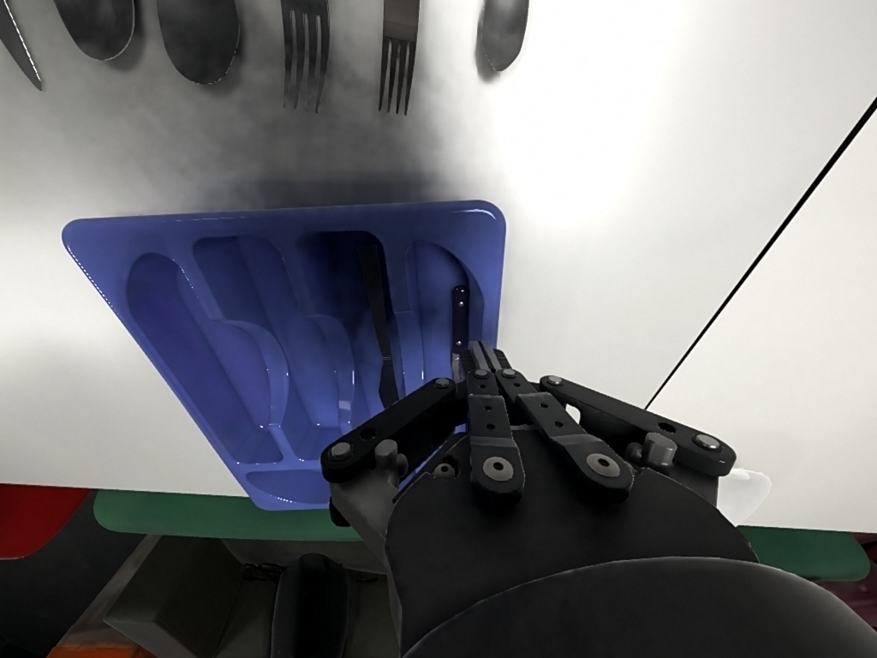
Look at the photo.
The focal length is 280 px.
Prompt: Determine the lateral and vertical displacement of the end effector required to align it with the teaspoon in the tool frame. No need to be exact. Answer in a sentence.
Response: In the plane perpendicular to the gripper's axis, the tool must move to align with the teaspoon by 0.00 m to the left and 0.01 m up.

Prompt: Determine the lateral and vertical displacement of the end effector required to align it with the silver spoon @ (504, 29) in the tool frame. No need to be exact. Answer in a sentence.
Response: In the plane perpendicular to the gripper's axis, the tool must move to align with the silver spoon @ (504, 29) by 0.02 m to the right and 0.18 m up.

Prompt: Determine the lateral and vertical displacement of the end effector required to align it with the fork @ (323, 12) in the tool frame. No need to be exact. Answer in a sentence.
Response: In the plane perpendicular to the gripper's axis, the tool must move to align with the fork @ (323, 12) by 0.09 m to the left and 0.18 m up.

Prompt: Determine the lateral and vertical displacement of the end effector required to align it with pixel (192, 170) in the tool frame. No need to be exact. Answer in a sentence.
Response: In the plane perpendicular to the gripper's axis, the tool must move to align with pixel (192, 170) by 0.19 m to the left and 0.11 m up.

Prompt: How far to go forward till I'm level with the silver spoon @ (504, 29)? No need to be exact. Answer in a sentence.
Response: Projected onto the approach axis, the distance from the fingertips to the silver spoon @ (504, 29) comes to 0.06 m.

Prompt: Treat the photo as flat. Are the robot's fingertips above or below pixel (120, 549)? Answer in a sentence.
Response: In the photo, the robot's fingertips are above pixel (120, 549).

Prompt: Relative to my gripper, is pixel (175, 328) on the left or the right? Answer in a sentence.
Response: In the photo, pixel (175, 328) is found to the left of the gripper.

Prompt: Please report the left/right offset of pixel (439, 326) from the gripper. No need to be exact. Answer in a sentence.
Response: The TCP must translate sideways to align with pixel (439, 326), by 0.02 m to the left.

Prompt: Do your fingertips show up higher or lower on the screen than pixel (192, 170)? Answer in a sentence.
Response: In the frame, the fingertips appear lower than pixel (192, 170).

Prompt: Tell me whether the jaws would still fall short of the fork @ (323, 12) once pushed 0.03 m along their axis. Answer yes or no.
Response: yes

